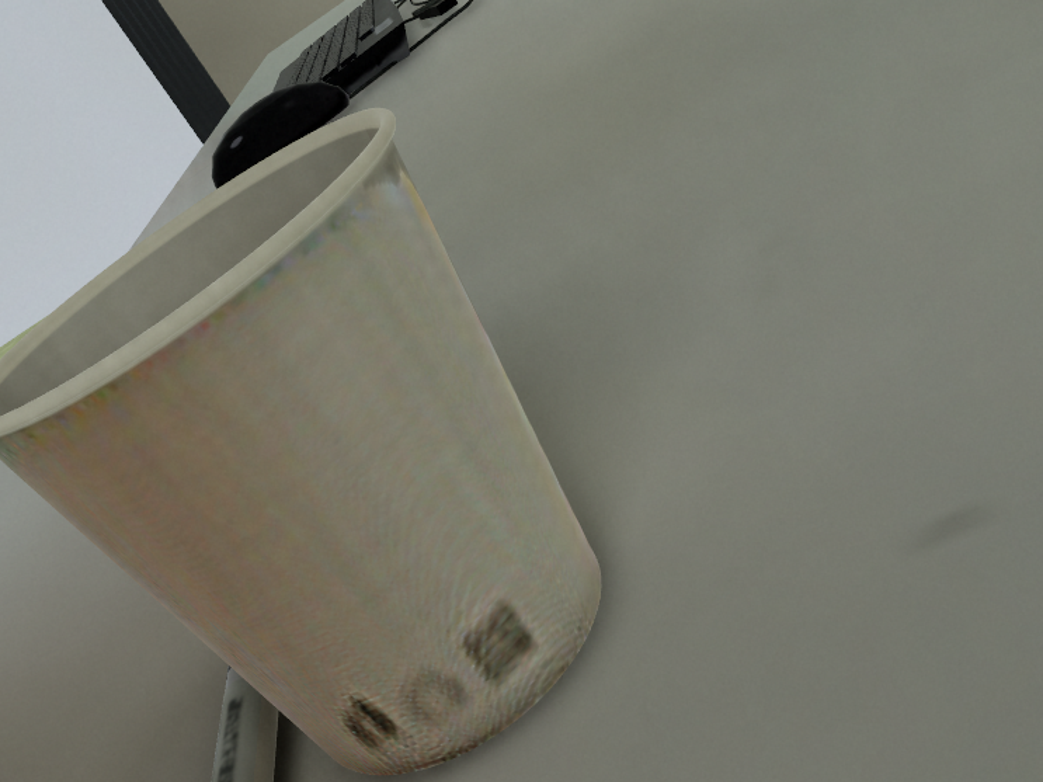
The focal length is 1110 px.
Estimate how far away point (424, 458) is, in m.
0.132
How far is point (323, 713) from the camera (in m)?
0.147
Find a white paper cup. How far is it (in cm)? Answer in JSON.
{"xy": [244, 451], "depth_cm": 12.3}
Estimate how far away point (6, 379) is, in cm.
16.0
